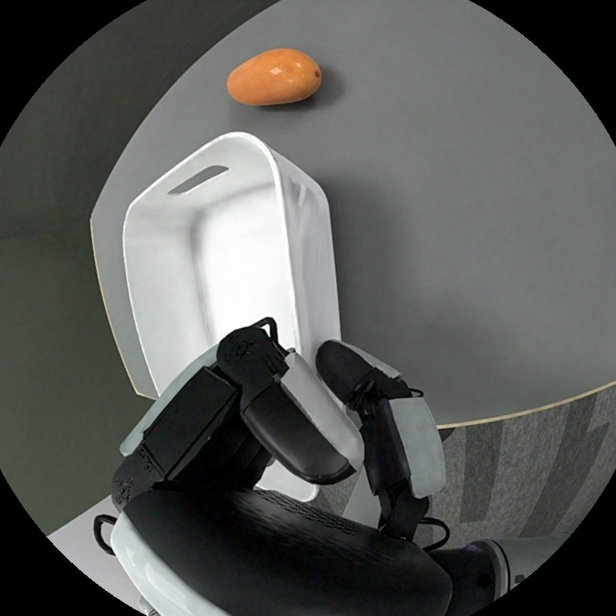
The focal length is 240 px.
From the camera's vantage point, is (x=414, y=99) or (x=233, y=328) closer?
(x=414, y=99)

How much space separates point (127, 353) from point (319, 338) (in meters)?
0.638

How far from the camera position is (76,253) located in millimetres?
692

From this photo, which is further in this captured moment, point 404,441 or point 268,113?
point 268,113

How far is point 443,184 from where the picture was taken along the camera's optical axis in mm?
153

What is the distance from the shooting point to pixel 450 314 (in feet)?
0.580

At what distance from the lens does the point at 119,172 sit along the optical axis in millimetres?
368

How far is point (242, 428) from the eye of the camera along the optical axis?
0.058 meters

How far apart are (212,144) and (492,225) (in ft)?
0.686

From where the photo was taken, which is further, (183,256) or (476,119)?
(183,256)

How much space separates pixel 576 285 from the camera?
112 mm

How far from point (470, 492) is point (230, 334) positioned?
1807 mm

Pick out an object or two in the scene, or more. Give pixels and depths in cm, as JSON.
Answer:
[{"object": "orange mango", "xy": [265, 74], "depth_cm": 13.4}]

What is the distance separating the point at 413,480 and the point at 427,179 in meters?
0.200

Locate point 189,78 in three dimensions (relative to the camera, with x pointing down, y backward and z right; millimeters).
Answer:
(-376, -227, -194)

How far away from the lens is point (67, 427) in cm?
49.9

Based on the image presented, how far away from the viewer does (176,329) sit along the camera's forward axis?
25.5cm

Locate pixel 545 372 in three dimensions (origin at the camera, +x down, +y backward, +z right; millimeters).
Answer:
(61, -140, 224)
